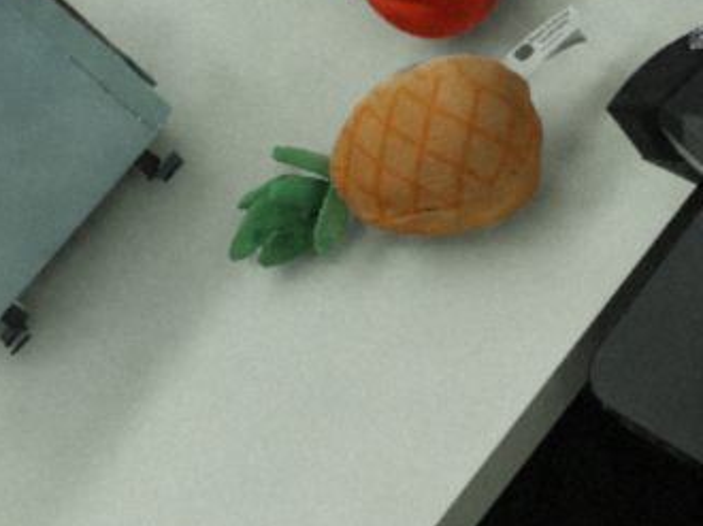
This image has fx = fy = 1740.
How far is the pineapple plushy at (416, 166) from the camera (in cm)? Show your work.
Actual span ≈ 7.9 cm
Edges: (384, 79), (442, 233)
Apparent span = √((442 - 384)² + (233 - 79)²) = 165 px
Distance = focal length × actual span / apparent span = 1740 × 7.9 / 165 = 83.3 cm
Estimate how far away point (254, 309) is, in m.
0.92
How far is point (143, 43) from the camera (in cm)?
107.4
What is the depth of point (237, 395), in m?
0.89
